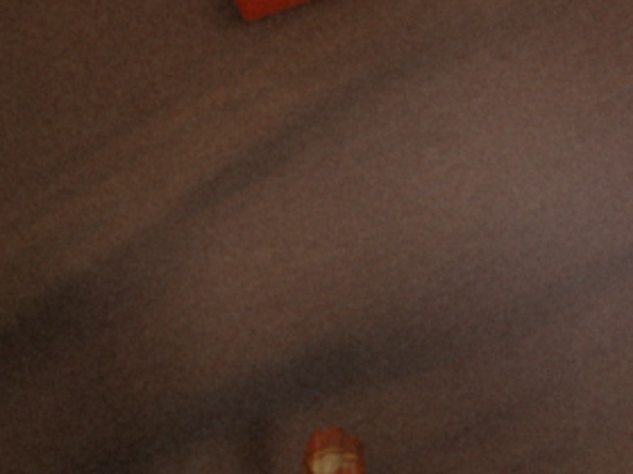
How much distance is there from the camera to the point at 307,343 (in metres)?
0.118

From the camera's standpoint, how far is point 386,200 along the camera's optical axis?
0.119 meters

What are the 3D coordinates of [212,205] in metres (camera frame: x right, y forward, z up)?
(-0.023, 0.123, 0.007)

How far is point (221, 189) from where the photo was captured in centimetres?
12.3

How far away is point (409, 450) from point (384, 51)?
3.50 inches

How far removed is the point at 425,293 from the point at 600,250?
41mm

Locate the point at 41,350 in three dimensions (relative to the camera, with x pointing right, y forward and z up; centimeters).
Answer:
(-6.7, 12.4, -2.7)

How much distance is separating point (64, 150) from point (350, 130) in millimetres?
70

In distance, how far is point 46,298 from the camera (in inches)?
4.93

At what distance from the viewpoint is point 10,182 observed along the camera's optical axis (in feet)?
0.426

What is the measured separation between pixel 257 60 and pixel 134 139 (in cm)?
3.4

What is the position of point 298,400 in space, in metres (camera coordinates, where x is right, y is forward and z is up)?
(-0.004, 0.117, -0.035)

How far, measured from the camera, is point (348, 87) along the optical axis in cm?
12.3

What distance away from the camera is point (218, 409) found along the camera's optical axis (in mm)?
118

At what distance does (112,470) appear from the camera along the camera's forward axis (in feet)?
0.391

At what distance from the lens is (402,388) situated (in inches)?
4.51

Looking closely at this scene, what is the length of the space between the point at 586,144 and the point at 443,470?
0.261 feet

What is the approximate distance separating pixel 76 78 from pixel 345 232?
7.9 centimetres
